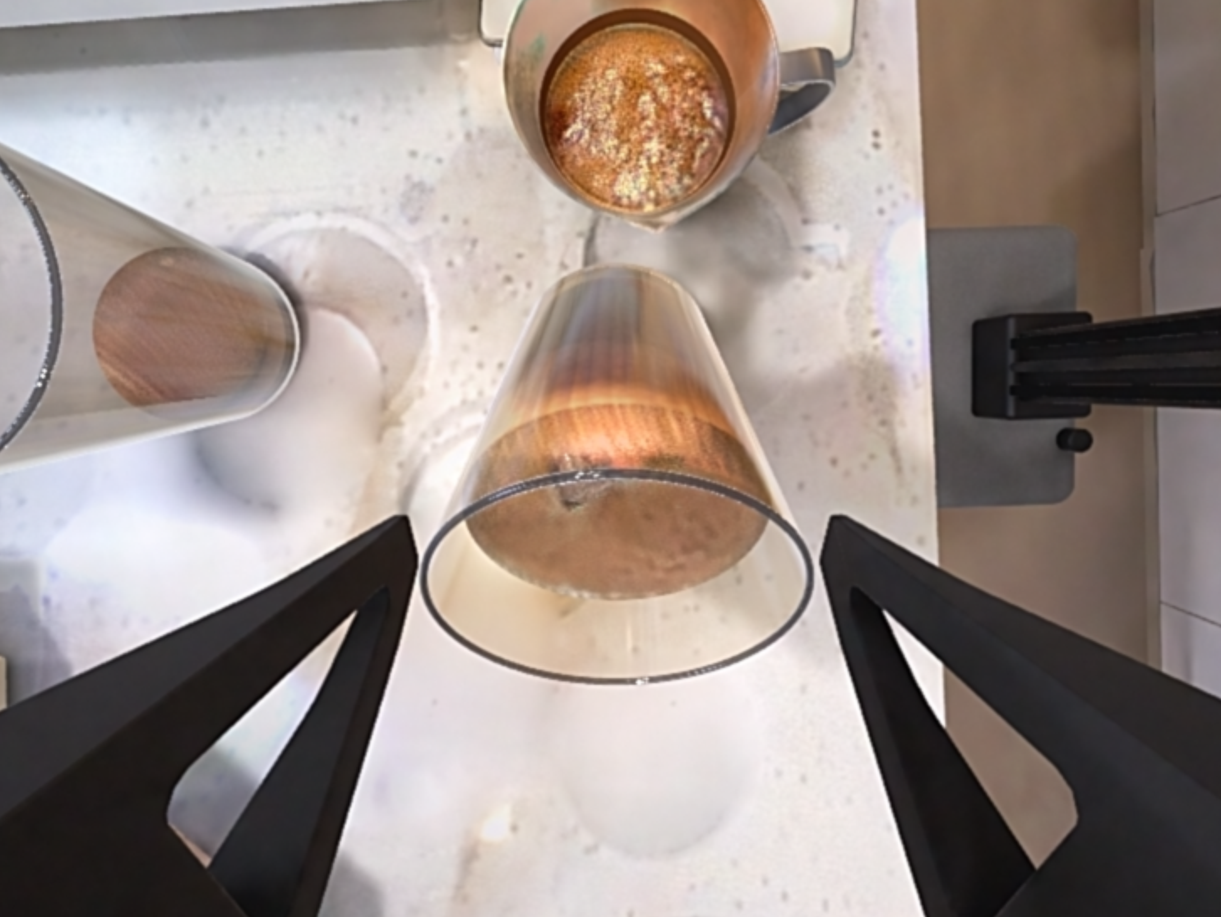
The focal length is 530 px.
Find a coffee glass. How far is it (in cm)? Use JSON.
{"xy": [676, 545], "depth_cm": 12.8}
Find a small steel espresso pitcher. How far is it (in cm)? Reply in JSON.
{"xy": [623, 46], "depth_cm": 16.0}
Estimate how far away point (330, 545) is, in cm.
19.8
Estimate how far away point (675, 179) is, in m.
0.162
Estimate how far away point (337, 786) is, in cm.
8.5
